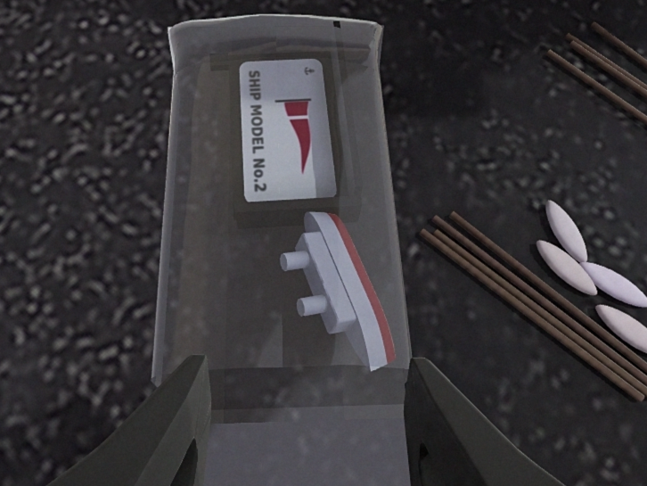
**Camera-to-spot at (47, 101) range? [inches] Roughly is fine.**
7

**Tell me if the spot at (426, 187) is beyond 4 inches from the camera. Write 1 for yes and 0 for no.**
1

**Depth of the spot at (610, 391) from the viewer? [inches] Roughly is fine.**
6

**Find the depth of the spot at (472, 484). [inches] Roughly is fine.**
3

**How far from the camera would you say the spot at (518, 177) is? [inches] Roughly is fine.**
7

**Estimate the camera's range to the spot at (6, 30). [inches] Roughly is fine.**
7

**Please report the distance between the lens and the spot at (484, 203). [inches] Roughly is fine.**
7

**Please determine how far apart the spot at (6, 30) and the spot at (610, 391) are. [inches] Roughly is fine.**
9

